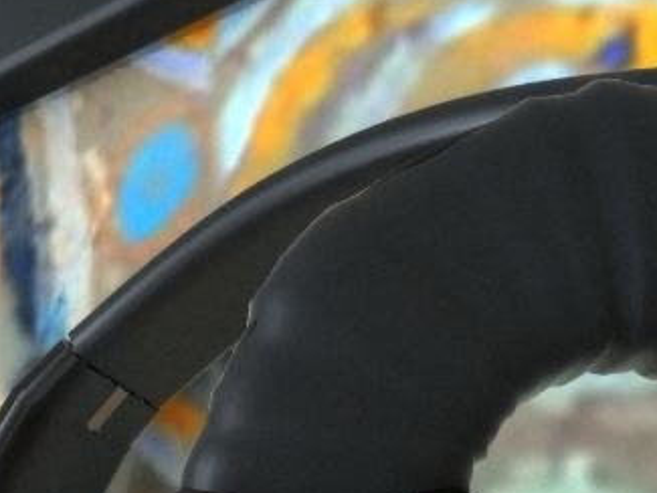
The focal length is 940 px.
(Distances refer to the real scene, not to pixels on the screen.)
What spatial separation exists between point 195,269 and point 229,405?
85mm

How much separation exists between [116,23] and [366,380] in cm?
15.7

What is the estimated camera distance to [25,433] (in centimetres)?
15.5

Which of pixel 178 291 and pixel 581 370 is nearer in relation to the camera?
pixel 581 370

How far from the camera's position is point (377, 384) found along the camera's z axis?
0.242 feet

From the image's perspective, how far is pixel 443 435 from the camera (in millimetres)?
73

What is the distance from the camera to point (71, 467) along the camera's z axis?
16.2 centimetres

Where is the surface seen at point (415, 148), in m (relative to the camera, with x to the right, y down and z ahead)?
(0.013, -0.015, 0.145)

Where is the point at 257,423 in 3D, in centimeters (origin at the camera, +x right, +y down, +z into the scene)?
(-0.6, 1.4, 7.2)

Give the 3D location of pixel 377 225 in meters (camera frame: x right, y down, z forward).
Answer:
(0.004, -0.002, 0.080)

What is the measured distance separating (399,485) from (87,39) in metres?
0.168

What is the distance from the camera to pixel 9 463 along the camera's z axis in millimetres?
153

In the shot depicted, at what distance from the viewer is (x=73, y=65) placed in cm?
22.2

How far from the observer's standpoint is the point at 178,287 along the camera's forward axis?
6.21 inches

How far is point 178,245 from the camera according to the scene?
158 millimetres

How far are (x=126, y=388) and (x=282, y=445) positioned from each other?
10.1 cm

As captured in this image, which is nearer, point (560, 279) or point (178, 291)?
point (560, 279)

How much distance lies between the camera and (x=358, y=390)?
0.241 ft
